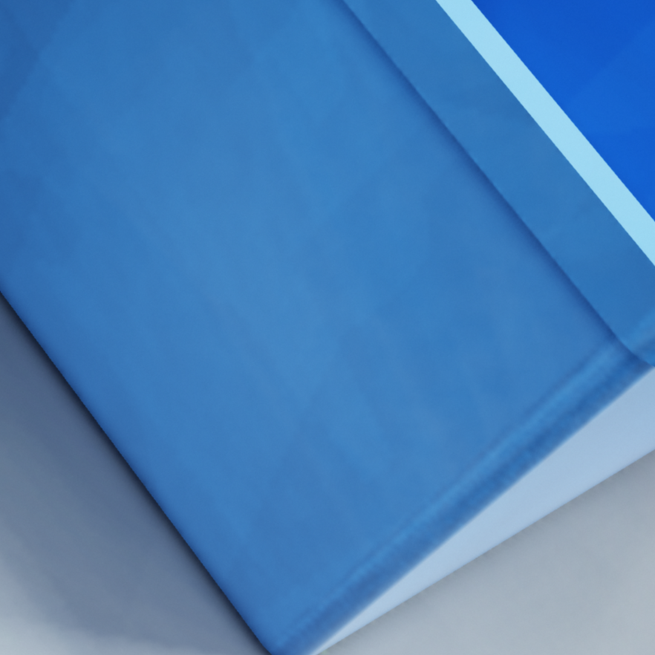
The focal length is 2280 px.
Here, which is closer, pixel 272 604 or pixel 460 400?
pixel 460 400

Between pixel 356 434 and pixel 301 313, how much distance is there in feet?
0.07

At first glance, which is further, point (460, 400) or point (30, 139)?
point (30, 139)

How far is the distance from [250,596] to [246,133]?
0.08 metres

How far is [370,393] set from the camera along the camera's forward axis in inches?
13.98

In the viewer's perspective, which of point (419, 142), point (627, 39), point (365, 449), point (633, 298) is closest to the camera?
point (633, 298)

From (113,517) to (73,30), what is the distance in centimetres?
8.3

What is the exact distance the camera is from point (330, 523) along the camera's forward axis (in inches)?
14.57

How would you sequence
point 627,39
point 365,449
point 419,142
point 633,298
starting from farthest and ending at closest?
point 627,39, point 365,449, point 419,142, point 633,298

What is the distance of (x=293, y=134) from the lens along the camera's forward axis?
0.35 metres

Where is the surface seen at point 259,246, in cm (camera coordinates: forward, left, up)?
(36.1, 1.1, 1.3)

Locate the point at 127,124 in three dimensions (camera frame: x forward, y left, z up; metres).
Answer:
(0.372, 0.033, 0.033)

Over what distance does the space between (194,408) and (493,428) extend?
63 millimetres

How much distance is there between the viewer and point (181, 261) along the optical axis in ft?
1.23

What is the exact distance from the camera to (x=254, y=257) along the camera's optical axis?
36.3cm

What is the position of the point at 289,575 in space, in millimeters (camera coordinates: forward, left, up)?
(380, 6, -41)

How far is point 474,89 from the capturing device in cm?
31.9

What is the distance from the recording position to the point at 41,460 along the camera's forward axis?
1.277 ft

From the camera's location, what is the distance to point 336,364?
0.36m

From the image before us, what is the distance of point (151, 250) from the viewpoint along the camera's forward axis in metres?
0.38

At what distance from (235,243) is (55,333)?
0.168 ft

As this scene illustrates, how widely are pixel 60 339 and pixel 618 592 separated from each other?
0.415 feet

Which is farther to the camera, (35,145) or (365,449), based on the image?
(35,145)
